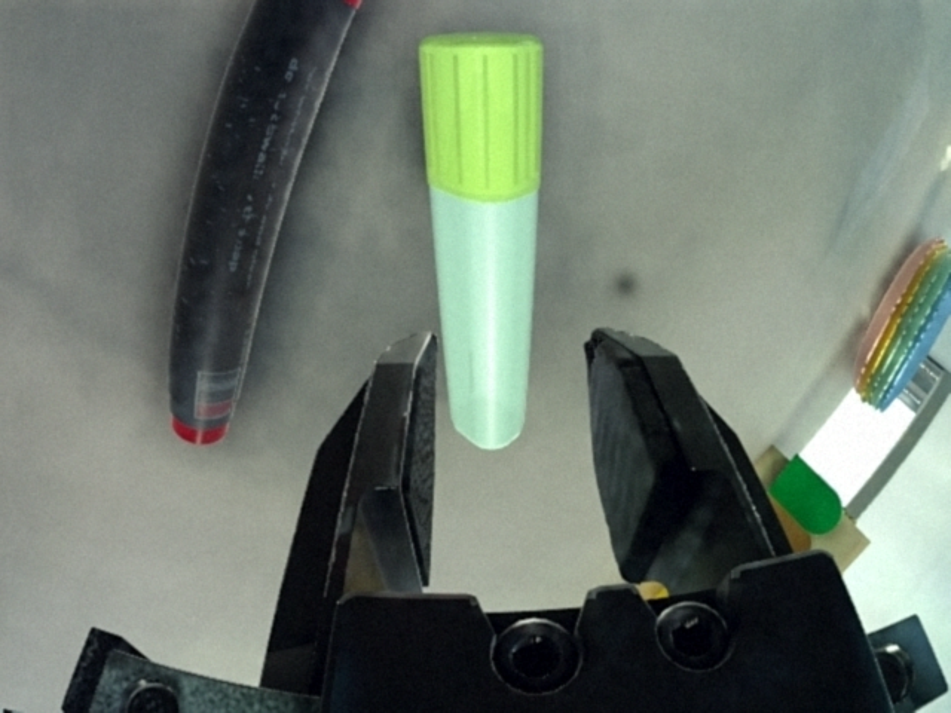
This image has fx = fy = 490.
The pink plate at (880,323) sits 42 cm from the gripper's fingertips.
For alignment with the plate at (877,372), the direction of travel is right.
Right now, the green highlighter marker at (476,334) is 1 cm from the gripper tips.
